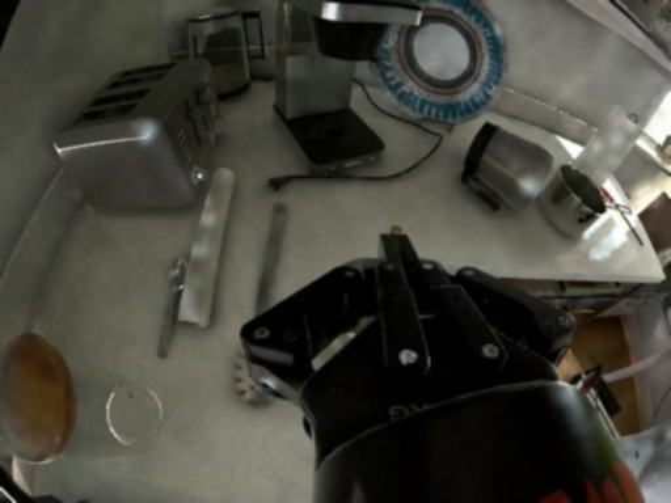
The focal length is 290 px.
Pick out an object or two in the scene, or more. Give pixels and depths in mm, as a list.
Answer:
- toaster (119, 126): 321 mm
- metal pot (566, 197): 514 mm
- glass jug (227, 25): 516 mm
- long flat strip (193, 299): 365 mm
- metal kitchen utensil (277, 218): 493 mm

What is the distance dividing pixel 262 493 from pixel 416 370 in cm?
36.0

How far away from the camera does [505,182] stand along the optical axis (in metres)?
0.522

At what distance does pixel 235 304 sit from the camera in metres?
0.407

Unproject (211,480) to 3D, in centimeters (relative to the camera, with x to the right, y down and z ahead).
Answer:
(-15.9, 29.3, 27.1)

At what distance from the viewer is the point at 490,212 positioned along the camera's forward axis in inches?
22.32

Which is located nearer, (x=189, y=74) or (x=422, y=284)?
(x=422, y=284)

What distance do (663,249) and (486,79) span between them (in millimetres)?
1009

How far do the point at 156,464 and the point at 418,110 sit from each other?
0.931 metres

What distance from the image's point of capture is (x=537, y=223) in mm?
574

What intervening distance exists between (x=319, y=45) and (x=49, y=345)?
1.720 feet

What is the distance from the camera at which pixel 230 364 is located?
14.17 inches

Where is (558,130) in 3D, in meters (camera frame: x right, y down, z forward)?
(0.879, -0.477, 0.847)

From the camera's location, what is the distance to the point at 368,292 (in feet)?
0.399

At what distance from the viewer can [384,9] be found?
305mm

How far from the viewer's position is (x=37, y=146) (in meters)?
0.308

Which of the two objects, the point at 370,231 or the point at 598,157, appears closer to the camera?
the point at 370,231

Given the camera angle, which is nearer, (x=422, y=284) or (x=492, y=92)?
(x=422, y=284)
